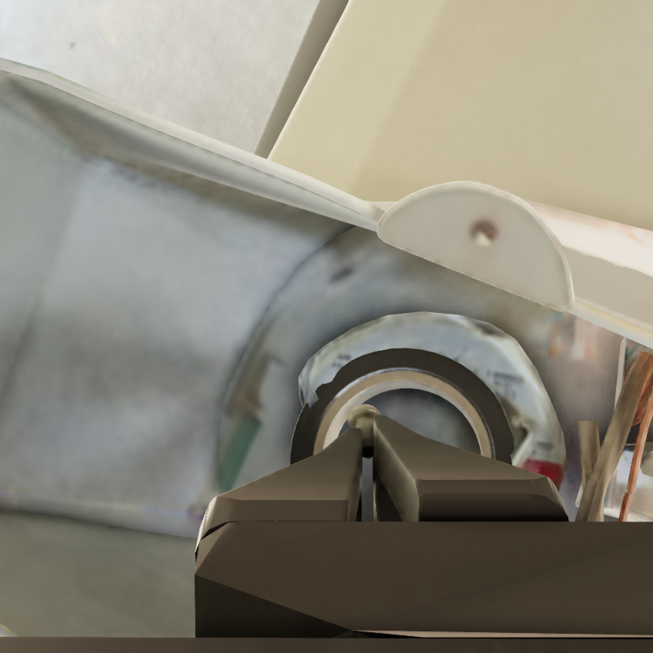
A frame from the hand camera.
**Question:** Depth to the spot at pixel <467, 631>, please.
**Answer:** It's 105 mm away.

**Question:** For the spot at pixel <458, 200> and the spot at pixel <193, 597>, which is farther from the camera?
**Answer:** The spot at pixel <193, 597> is the more distant one.

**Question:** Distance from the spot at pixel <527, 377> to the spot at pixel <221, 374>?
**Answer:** It's about 78 mm.

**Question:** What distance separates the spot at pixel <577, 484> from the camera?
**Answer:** Roughly 226 mm from the viewpoint.

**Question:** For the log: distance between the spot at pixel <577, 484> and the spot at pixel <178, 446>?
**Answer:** The distance is about 100 mm.

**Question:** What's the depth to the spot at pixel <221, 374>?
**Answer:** 237 mm or so.

